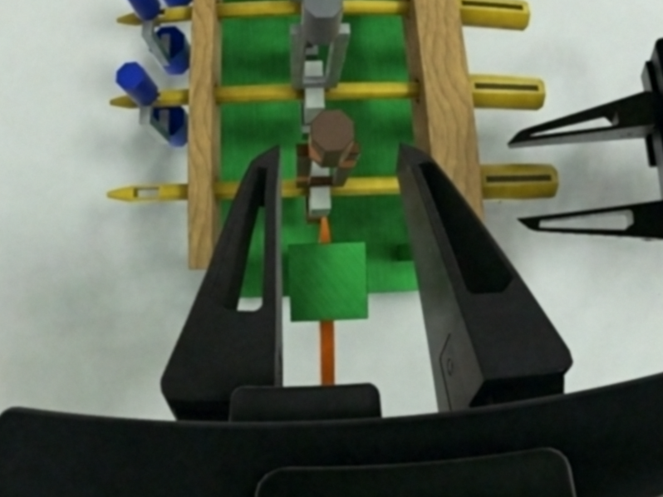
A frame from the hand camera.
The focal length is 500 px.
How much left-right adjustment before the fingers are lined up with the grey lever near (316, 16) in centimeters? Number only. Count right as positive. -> -0.5
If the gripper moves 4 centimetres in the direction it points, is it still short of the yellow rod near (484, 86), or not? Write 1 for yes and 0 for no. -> 1
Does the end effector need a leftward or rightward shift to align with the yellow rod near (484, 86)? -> right
